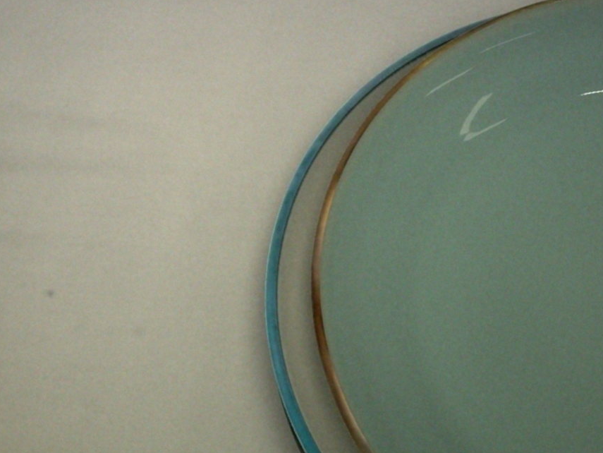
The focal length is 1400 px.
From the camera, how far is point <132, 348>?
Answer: about 15.9 in
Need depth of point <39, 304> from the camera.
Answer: about 16.3 in
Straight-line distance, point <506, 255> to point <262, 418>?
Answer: about 3.2 in
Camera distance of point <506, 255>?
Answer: about 15.4 in
